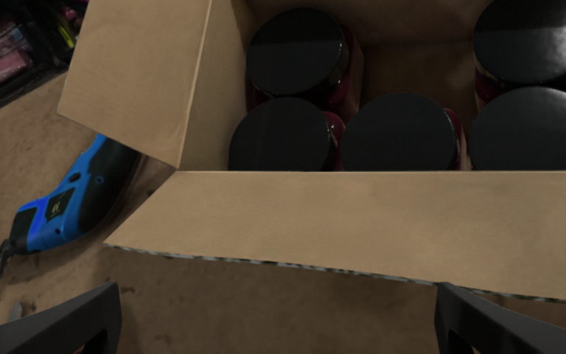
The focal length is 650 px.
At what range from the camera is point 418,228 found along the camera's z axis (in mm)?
347

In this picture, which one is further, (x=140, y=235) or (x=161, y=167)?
(x=161, y=167)

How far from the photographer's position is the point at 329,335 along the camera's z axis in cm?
51.4

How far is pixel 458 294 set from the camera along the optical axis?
165 millimetres

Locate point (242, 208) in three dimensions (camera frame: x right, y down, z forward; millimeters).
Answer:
(-24, 19, 396)

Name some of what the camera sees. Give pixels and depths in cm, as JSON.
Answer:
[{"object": "blue electric scissors", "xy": [115, 162], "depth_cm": 61.1}]

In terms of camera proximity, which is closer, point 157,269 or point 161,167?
point 157,269

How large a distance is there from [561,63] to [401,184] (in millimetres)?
164

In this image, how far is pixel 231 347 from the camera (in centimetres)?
53.8

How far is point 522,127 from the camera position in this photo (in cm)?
44.8

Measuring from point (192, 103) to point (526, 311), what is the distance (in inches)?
11.22

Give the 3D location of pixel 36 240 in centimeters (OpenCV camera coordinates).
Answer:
(-23.0, 5.9, 61.0)

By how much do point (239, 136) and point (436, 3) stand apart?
0.627 ft

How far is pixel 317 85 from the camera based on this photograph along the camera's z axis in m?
0.521

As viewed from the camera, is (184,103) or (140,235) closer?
(140,235)

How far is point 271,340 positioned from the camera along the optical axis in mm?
529

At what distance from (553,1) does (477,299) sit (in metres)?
0.384

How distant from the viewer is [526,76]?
1.514 ft
